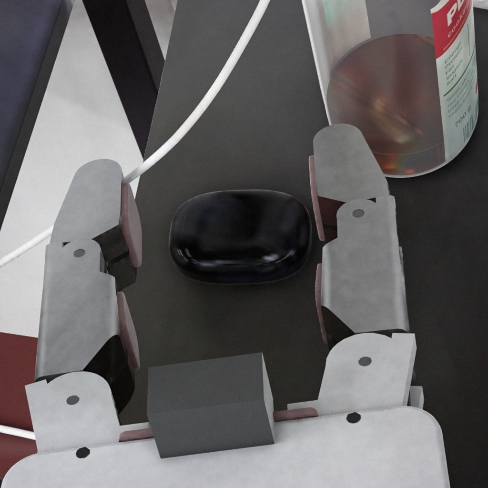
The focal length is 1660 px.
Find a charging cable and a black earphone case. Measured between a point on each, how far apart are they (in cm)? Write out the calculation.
Charging cable: at (257, 18), depth ≈ 66.5 cm
Black earphone case: at (272, 222), depth ≈ 72.8 cm
Gap in the image plane ≈ 8.1 cm
Depth gap = 72.8 - 66.5 = 6.3 cm
Straight-line distance = sqrt(gap in the image plane^2 + depth gap^2) = sqrt(8.1^2 + 6.3^2) = 10.3 cm
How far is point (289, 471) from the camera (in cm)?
56.0
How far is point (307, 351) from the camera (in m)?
0.721
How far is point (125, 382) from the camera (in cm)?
64.3
